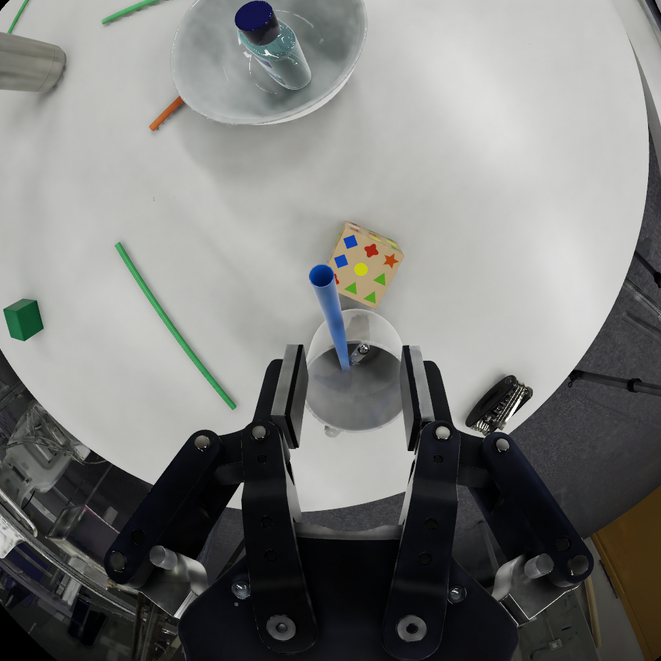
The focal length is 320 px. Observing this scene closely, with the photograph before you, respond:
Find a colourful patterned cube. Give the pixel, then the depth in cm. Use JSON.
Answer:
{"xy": [356, 248], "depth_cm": 24.7}

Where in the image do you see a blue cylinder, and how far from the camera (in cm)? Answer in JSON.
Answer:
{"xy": [326, 279], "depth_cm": 11.2}

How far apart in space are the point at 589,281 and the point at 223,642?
1.427ft

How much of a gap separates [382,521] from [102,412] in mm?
1767

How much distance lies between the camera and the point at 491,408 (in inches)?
13.52

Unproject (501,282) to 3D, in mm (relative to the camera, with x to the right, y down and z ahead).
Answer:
(181, -49, 303)

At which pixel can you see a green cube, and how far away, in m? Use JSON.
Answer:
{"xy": [18, 323], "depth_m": 0.323}

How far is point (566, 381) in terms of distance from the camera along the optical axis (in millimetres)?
1201

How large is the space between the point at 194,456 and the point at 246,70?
0.312m

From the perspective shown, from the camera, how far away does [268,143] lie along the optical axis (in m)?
0.261

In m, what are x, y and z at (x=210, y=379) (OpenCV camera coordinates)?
(-0.148, 0.061, 0.374)

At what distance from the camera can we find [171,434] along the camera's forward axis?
1.437 ft

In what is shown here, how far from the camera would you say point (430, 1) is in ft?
0.587

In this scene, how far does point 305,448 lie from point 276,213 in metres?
0.304

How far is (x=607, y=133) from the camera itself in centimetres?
21.1

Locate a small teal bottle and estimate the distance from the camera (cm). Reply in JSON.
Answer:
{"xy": [287, 64], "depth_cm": 17.1}

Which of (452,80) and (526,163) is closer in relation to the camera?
(452,80)

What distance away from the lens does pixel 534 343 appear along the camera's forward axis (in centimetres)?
33.1

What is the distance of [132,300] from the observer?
344 millimetres

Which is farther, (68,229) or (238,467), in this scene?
(68,229)

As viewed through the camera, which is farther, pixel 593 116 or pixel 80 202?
pixel 80 202
